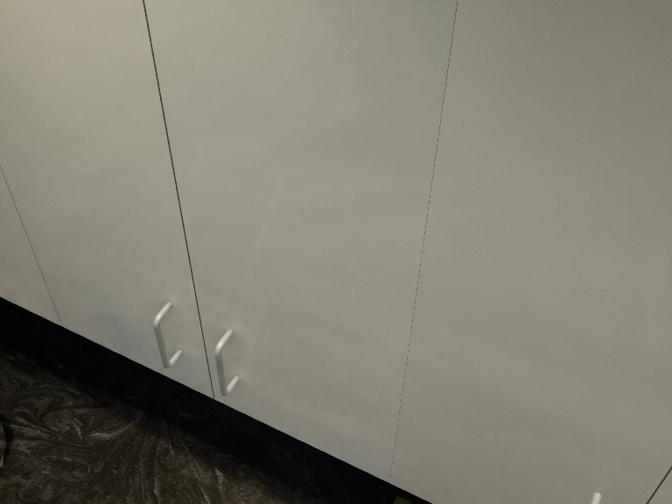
Q1. How far back from the lens is the cupboard door at pixel (283,101) in cm? Number only.
A1. 65.2

Q2. What's the camera's distance to the spot at (353,41) in cm? Number only.
A2. 57.8

Q3. What distance is the spot at (269,353) from the camera at in cm? Number only.
A3. 93.7

Q4. please estimate depth for the spot at (88,365)
Answer in cm. Number only.
A4. 167.5

Q5. In this photo, does the spot at (414,74) lie less than 75 centimeters from the point the shot was taken from?
A5. Yep.

Q6. The spot at (320,0) vs the spot at (128,78), which is nearer the lens?
A6. spot at (320,0)

